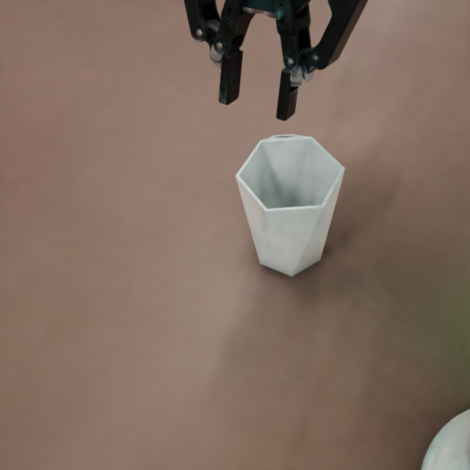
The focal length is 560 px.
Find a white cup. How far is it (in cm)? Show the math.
Pixel: (278, 179)
Opposite edges: (265, 265), (300, 135)
Apparent size = sqrt((300 - 265)^2 + (265 - 135)^2) = 135 px
Physical size: about 12.2 cm
Depth = focal length * physical size / apparent size = 560 * 12.2 / 135 = 50.6 cm
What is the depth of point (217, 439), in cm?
42.7
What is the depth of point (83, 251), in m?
0.542
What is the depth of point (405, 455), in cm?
41.1
